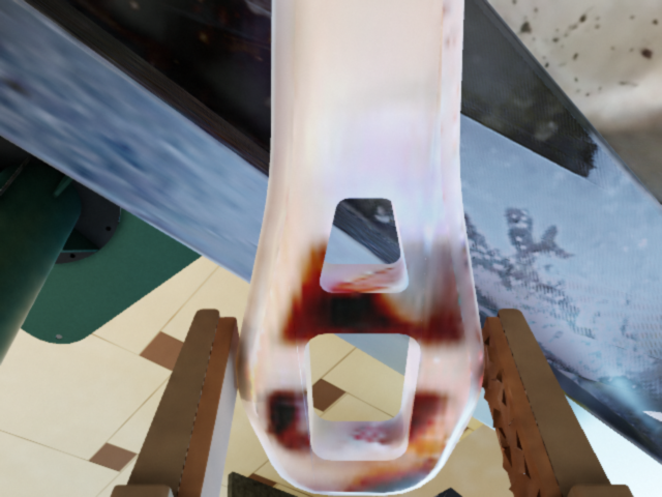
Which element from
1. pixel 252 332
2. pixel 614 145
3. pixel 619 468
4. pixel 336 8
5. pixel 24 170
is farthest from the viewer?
pixel 24 170

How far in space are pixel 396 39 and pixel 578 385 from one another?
26.2 centimetres

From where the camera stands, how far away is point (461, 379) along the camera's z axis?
0.092 meters

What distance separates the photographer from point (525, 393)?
0.273 feet

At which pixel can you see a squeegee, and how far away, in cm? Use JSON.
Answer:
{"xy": [361, 65], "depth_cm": 6.9}

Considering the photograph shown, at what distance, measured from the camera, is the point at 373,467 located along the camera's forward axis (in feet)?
0.337

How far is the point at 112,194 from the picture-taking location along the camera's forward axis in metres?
0.164

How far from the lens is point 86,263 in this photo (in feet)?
3.095

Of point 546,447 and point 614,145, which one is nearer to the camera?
point 546,447

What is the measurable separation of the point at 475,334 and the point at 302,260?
0.106 ft

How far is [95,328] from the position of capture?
3.366 feet

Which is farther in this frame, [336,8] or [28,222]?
[28,222]

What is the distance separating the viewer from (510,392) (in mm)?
84

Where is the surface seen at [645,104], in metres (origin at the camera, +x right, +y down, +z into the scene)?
(0.204, -0.094, 0.346)

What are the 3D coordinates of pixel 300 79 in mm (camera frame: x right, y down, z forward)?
(-4, -22, 69)

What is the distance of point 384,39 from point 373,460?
0.247ft

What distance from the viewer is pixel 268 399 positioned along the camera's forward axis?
95 mm
